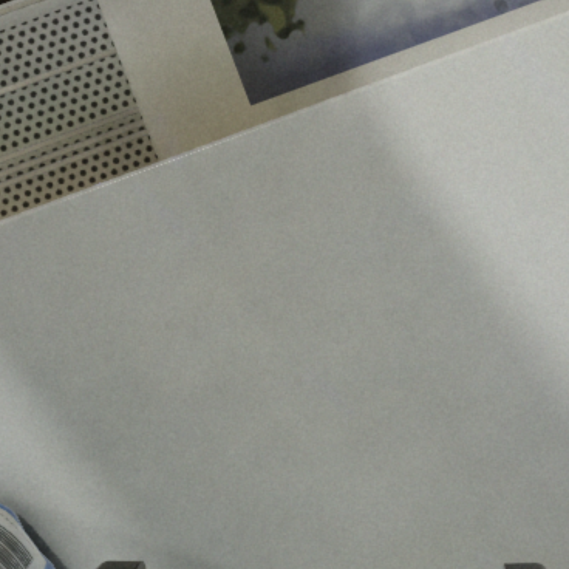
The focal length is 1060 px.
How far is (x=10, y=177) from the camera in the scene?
54.2cm

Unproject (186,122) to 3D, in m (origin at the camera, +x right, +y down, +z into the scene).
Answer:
(-0.049, -0.081, 0.532)

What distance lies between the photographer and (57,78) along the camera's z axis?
535mm

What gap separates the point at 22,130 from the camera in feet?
1.768

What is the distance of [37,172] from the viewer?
54.0 centimetres

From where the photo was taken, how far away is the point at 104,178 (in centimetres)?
54.0

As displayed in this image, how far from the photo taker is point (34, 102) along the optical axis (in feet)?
1.762

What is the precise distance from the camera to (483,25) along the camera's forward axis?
52.3 cm

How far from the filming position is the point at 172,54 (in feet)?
1.734

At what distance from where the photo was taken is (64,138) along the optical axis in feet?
1.765

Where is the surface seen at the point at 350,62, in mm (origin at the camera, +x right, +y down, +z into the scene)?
(33, -112, 527)
